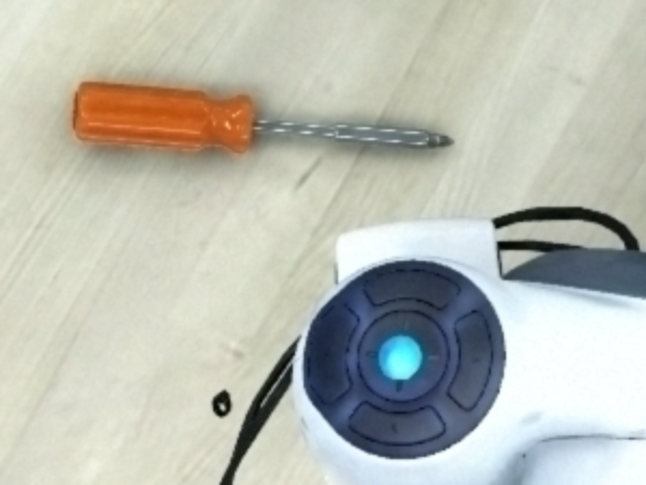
Could you estimate how far point (78, 378) is from the camera? -> About 1.4 metres.
how far point (352, 453) from point (244, 162) -> About 0.5 metres apart.
Depth of the orange screwdriver located at (141, 117) from the viewer? -> I'd say 1.4 metres.
